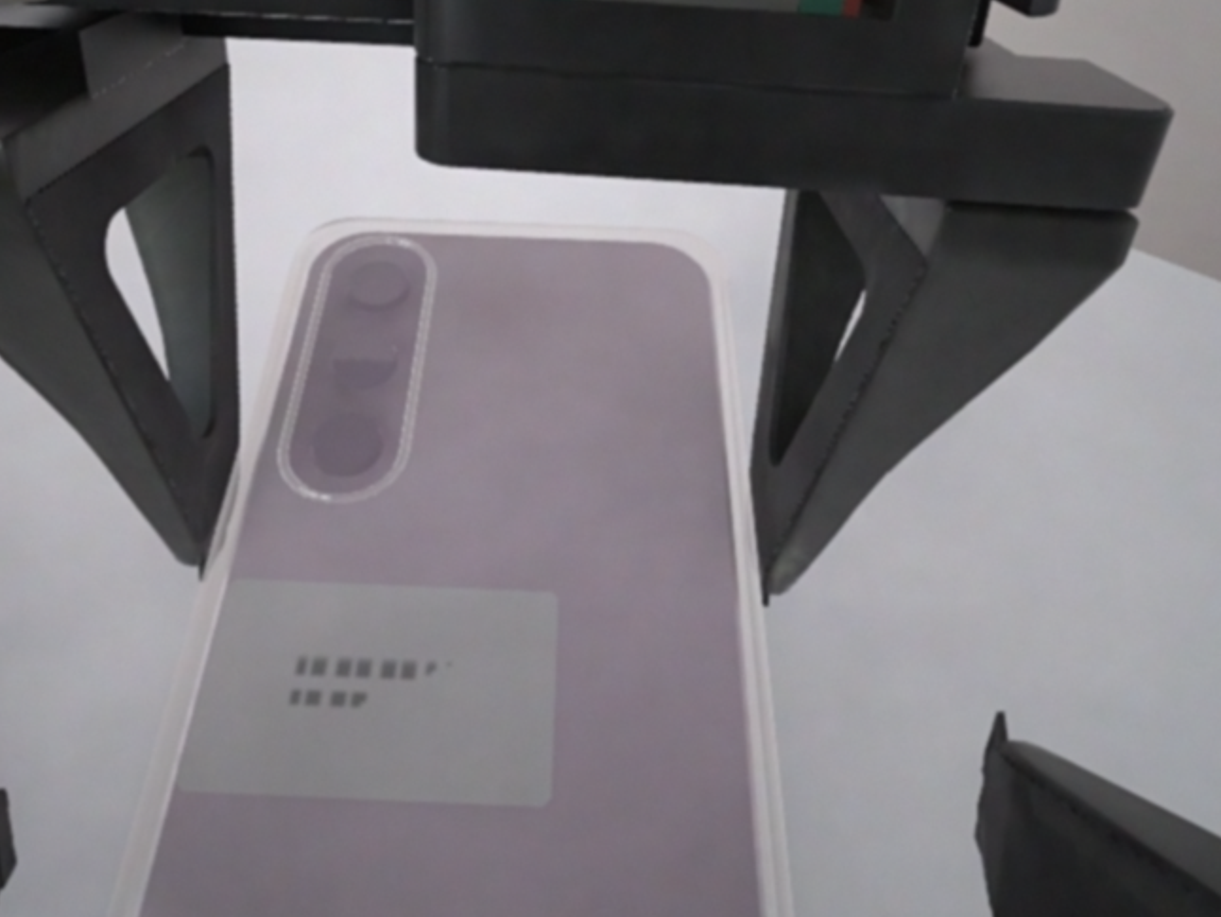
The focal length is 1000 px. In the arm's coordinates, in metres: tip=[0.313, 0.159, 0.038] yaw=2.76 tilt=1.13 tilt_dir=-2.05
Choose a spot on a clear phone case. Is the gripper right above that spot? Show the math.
Clear phone case: pixel (344, 740)
Going straight down, the gripper lands at: (461, 903)
Gap right in the picture ~ -0.016 m
Gap up in the picture ~ 0.017 m
Picture right, in the arm's axes = (cos(yaw), sin(yaw)) = (cos(2.76), sin(2.76)) = (-0.928, 0.372)
Picture up, in the arm's axes = (-sin(yaw), cos(yaw)) = (-0.372, -0.928)
Move = gap right * picture right + gap up * picture up = -0.016 * (-0.928, 0.372) + 0.017 * (-0.372, -0.928) = (0.009, -0.022) m
Goal = tip + move = (0.313, 0.159) + (0.009, -0.022) = (0.322, 0.137) m
Length of the move = sqrt(0.009**2 + (-0.022)**2) = 0.024 m
Lined up (within 0.02 m)? 0.024 >= 0.02, so no
